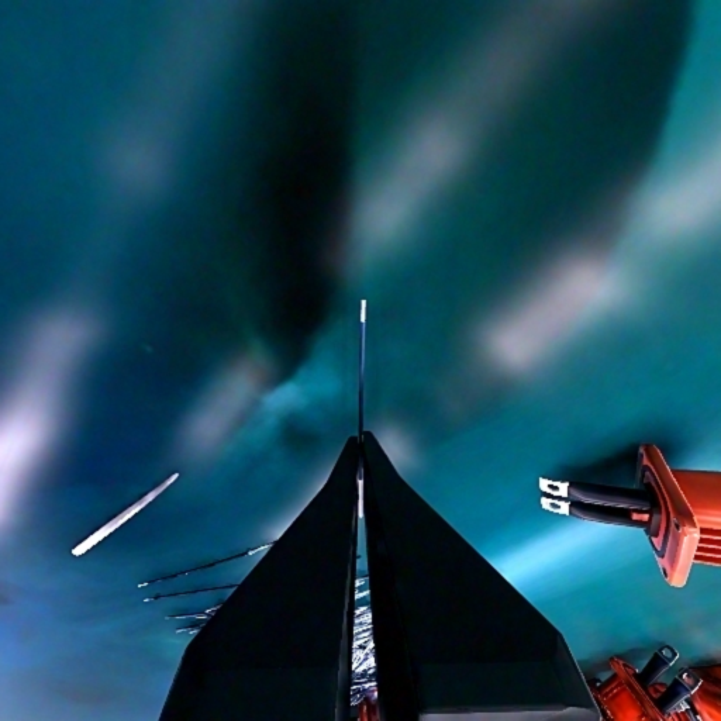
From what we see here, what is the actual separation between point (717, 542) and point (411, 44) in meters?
0.175

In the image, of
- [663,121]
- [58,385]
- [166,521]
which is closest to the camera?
[663,121]

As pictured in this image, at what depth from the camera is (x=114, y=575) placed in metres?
0.162

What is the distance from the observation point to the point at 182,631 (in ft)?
0.635

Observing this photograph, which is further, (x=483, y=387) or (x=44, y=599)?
(x=44, y=599)

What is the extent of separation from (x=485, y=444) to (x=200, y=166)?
134 millimetres

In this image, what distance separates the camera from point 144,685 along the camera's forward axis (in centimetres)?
23.2

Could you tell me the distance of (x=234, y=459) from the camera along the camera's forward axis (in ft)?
0.410

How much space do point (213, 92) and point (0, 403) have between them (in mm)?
131

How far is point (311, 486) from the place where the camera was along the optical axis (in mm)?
133

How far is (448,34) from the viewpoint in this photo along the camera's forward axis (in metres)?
0.067

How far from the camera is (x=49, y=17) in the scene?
6.4 cm

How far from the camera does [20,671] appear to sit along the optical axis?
0.216 meters

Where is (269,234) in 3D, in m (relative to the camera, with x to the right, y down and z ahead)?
(-0.026, -0.036, 0.085)

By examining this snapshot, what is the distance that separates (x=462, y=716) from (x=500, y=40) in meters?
0.116

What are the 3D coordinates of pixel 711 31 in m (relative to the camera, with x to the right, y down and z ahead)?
(0.079, -0.074, 0.067)

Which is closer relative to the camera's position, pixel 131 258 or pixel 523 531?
pixel 131 258

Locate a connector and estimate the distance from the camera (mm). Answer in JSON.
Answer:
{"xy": [668, 511], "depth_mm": 103}
